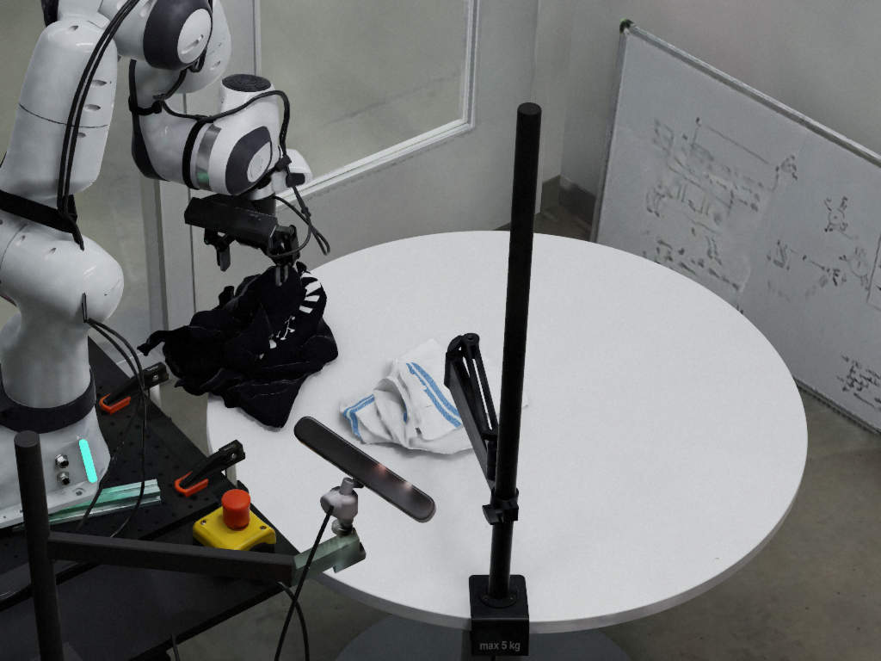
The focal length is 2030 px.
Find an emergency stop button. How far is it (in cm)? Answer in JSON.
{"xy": [238, 501], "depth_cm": 255.1}
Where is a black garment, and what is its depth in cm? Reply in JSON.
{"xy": [261, 352], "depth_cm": 304.6}
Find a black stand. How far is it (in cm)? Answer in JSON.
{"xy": [513, 393], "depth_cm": 249.9}
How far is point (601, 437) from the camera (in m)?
3.003
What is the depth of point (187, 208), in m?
2.882
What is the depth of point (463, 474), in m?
2.929
